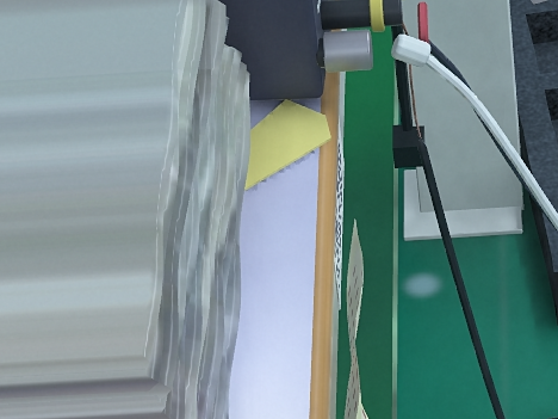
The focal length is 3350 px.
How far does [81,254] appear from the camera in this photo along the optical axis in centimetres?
107.7

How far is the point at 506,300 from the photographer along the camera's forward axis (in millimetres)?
1562

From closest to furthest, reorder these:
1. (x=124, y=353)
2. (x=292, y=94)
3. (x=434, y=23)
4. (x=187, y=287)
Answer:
(x=124, y=353) → (x=187, y=287) → (x=292, y=94) → (x=434, y=23)

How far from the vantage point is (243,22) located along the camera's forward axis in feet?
4.172

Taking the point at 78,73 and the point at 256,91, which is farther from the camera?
the point at 256,91

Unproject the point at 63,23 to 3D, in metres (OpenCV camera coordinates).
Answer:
(-0.076, -0.066, 1.182)

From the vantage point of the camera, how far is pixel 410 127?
1.581 metres

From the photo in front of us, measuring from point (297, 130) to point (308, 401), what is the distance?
155mm

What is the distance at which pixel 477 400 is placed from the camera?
1509mm

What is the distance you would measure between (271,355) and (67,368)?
15.3 centimetres

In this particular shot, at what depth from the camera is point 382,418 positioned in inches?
59.31

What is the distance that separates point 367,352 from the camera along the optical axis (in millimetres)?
1543

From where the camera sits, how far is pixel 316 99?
1.298m

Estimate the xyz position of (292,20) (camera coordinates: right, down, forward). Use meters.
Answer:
(0.005, -0.071, 1.269)

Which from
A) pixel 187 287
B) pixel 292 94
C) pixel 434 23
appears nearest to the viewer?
pixel 187 287

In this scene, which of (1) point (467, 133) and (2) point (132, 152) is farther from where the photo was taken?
(1) point (467, 133)

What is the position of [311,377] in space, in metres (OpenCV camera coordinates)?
(0.011, 0.059, 1.166)

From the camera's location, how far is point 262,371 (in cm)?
117.2

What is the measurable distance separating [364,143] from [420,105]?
9.7cm

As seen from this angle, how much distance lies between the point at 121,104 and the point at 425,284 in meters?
0.459

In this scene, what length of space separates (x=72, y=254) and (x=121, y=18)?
13.2cm

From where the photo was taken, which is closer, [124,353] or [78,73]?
[124,353]

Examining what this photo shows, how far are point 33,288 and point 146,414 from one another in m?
0.057
